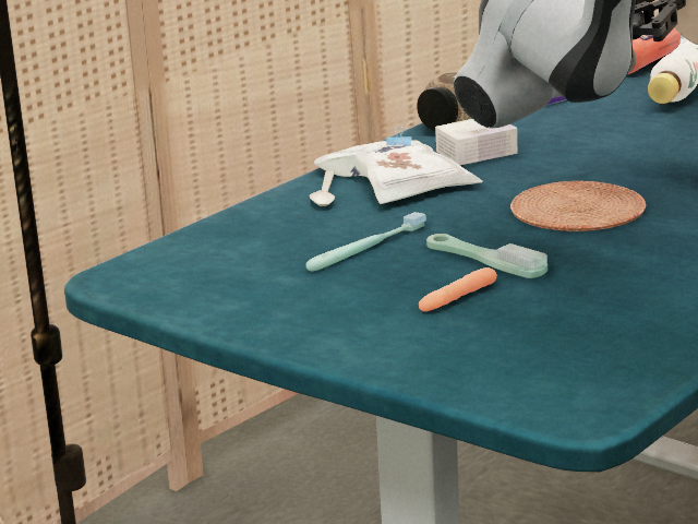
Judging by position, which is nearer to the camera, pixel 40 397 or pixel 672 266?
pixel 672 266

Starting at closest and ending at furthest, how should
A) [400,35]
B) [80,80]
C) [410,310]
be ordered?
1. [410,310]
2. [80,80]
3. [400,35]

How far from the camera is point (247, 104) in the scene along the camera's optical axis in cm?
283.6

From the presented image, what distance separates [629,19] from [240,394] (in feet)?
4.629

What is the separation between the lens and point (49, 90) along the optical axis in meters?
2.475

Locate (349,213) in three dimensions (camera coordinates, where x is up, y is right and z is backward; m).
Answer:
(0.060, 0.001, -2.020)

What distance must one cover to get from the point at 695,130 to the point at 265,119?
0.886 m

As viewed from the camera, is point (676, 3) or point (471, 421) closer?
point (471, 421)

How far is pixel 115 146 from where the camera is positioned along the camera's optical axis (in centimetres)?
261.9

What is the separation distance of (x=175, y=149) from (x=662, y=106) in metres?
0.830

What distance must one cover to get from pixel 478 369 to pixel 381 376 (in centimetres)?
9.5

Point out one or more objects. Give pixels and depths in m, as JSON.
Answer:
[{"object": "light stand", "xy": [67, 474], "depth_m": 2.430}, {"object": "white pouch", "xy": [417, 169], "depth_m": 2.078}, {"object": "light green toothbrush", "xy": [409, 222], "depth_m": 1.952}, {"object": "orange stick", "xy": [467, 286], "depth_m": 1.762}, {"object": "coaster", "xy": [586, 203], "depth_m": 1.991}]

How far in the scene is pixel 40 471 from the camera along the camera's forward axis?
2.608m

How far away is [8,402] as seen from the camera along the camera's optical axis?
2520 mm

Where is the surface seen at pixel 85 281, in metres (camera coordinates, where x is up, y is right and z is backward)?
(-0.022, -0.299, -1.862)

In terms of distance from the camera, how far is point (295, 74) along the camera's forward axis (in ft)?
9.532

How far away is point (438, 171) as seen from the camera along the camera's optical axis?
6.825 ft

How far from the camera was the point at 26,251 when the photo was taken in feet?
7.549
